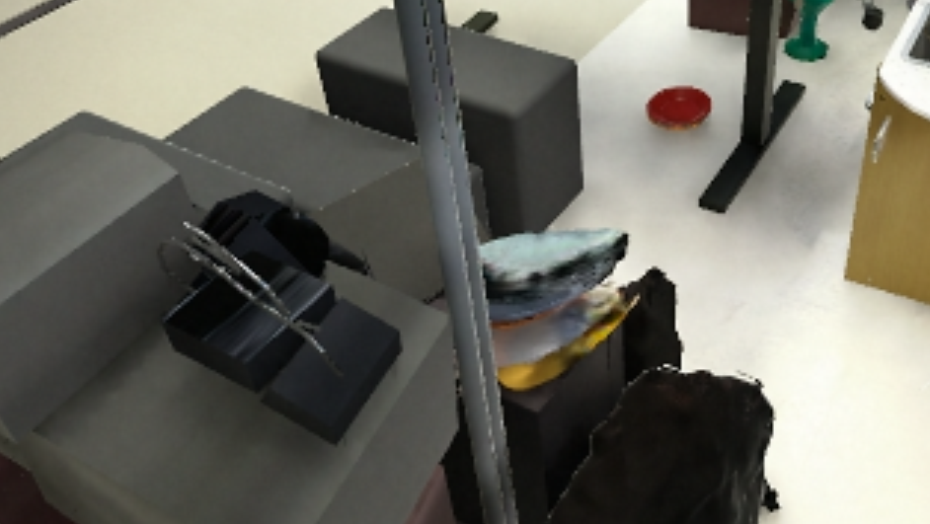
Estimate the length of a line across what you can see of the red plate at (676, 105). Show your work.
True size ~ 17.5 cm
Edges: (645, 106), (710, 106)
Size in pixels = 710 - 645 = 65 px
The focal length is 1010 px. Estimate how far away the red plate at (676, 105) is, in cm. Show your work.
Distance = focal length * true size / size in pixels = 1010 * 17.5 / 65 = 271.9 cm
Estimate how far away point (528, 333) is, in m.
1.533
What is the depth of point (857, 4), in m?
3.216
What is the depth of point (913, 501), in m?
1.809
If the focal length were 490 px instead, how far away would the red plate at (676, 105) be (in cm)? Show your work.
Distance = focal length * true size / size in pixels = 490 * 17.5 / 65 = 131.9 cm
